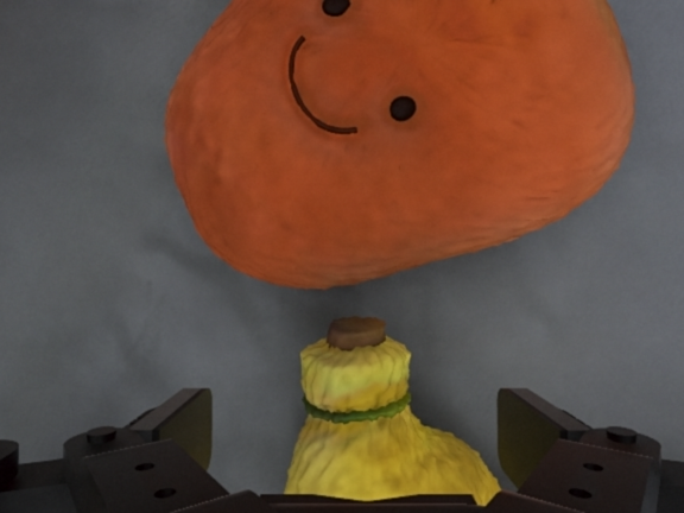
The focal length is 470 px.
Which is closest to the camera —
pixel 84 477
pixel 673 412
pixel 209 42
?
pixel 84 477

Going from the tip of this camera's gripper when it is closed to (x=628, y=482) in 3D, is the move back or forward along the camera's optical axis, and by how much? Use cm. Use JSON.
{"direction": "back", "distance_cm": 7.6}

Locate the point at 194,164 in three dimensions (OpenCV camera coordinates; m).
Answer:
(-0.057, -0.035, 0.180)

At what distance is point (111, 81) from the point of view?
25.2 centimetres

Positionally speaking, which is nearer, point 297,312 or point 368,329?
point 368,329

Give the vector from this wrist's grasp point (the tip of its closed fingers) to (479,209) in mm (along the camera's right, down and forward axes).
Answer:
(48, -64, 44)

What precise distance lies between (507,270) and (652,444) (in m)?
0.17

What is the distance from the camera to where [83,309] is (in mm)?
253

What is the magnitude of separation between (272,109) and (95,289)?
0.16m

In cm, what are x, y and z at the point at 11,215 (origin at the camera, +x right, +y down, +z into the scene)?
(-17.8, -2.2, 25.3)

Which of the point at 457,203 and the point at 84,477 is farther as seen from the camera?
the point at 457,203

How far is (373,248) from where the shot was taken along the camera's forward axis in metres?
0.18

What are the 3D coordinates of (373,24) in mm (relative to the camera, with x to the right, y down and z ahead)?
(11, -79, 159)

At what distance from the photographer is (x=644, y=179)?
25.1 centimetres

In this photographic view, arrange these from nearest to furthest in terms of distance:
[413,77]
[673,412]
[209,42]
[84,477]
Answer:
[84,477]
[413,77]
[209,42]
[673,412]

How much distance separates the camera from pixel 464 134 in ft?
0.54

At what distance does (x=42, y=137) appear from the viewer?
25.1 cm

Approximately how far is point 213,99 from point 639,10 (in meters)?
0.24

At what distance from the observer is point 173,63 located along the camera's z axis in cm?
25.2

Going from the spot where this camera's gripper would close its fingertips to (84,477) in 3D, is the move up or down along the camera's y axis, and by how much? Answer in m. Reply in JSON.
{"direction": "up", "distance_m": 0.017}

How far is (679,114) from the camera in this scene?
252mm

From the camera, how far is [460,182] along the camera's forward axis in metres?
0.17

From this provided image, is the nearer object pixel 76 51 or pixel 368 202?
pixel 368 202

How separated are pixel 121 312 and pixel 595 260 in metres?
0.26

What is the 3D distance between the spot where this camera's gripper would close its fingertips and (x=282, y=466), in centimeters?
13.9

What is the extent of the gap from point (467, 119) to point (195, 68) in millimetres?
104

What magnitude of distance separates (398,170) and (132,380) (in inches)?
7.37
